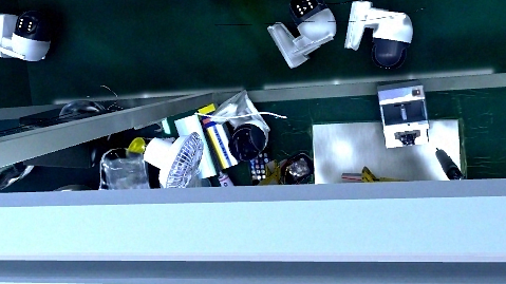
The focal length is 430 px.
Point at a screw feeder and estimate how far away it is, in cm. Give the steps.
Pixel: (401, 124)
Edges: (400, 83), (408, 145)
Size in pixels = sqrt((408 - 400)**2 + (145 - 83)**2) = 63 px
Real size ~ 19.0 cm
Distance = focal length * real size / size in pixels = 430 * 19.0 / 63 = 129.7 cm
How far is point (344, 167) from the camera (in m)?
1.415
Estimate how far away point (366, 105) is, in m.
1.386
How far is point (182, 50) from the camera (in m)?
1.477
